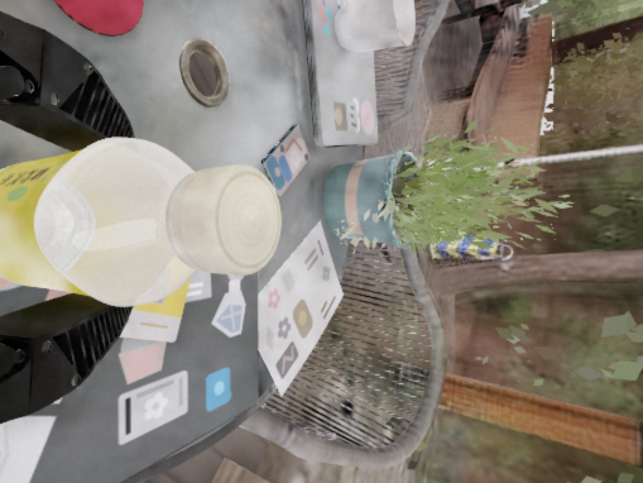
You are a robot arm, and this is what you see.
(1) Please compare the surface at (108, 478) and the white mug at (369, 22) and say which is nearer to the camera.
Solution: surface at (108, 478)
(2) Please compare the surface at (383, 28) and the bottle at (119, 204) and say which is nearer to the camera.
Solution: bottle at (119, 204)
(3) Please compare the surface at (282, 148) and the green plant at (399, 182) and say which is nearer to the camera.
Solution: surface at (282, 148)
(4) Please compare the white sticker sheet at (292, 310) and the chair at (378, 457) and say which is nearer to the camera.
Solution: white sticker sheet
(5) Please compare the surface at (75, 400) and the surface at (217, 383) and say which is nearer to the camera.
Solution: surface at (75, 400)
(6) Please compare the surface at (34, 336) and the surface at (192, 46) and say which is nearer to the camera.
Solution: surface at (34, 336)
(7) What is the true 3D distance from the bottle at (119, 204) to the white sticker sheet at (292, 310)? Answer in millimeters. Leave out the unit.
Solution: 432
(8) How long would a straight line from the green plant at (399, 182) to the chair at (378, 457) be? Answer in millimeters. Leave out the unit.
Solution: 560
